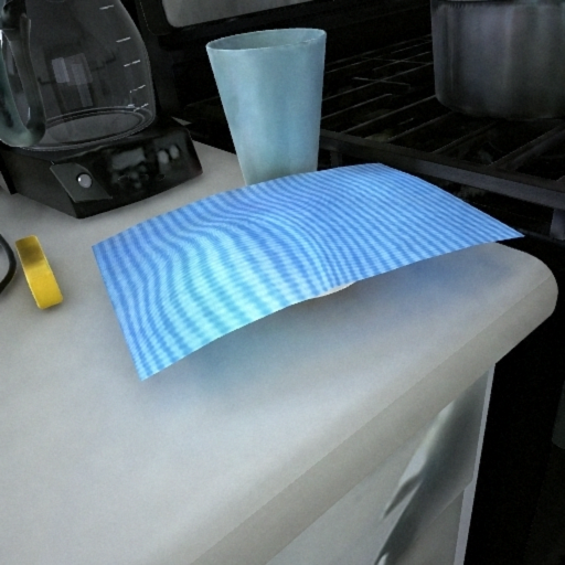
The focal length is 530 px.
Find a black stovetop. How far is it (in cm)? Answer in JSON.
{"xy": [543, 193], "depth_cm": 34.9}
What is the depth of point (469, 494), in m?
0.48
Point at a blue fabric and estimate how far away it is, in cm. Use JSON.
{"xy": [323, 233], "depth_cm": 31.6}
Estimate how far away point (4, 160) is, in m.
0.52
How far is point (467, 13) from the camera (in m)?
0.43
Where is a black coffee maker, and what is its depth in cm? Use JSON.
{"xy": [93, 174], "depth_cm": 46.7}
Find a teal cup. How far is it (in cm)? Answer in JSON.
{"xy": [257, 77], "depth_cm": 36.4}
